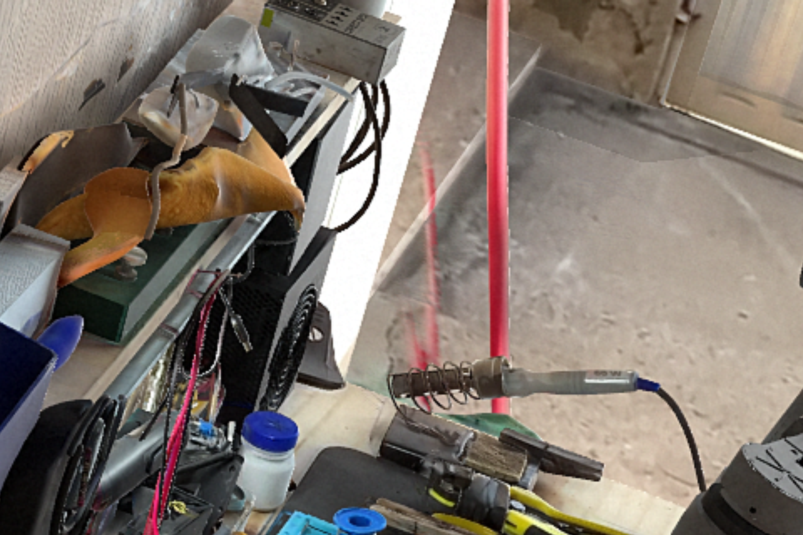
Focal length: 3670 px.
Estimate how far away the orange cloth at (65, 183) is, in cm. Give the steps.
Real size ≈ 9.6 cm
Endpoints: (26, 152), (139, 242)
Apparent size = √((139 - 26)² + (242 - 152)²) = 144 px
Depth = focal length × real size / apparent size = 3670 × 9.6 / 144 = 244.7 cm
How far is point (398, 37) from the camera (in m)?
2.827
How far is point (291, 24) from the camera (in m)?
2.811
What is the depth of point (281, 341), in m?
2.906
